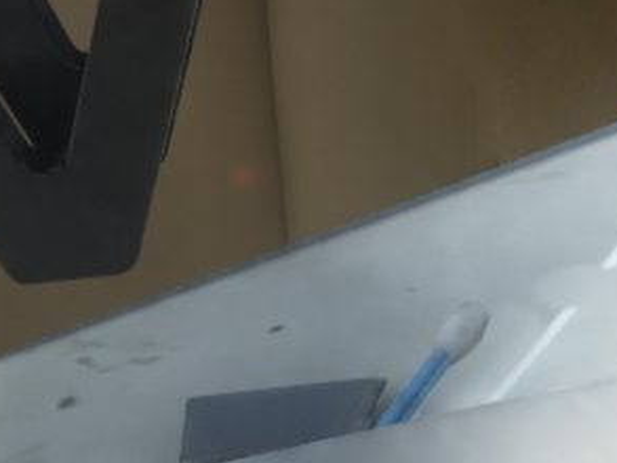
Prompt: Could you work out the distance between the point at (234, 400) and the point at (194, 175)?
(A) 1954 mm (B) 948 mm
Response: B

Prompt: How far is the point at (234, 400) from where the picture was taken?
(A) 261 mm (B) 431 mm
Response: A

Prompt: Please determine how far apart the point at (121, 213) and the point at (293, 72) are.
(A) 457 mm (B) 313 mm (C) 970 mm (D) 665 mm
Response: C

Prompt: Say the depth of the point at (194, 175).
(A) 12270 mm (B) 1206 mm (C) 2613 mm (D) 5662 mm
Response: B

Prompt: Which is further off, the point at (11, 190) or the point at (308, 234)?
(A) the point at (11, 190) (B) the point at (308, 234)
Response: B

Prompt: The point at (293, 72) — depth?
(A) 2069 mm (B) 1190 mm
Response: B

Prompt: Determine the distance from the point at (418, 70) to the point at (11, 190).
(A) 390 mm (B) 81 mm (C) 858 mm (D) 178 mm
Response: C

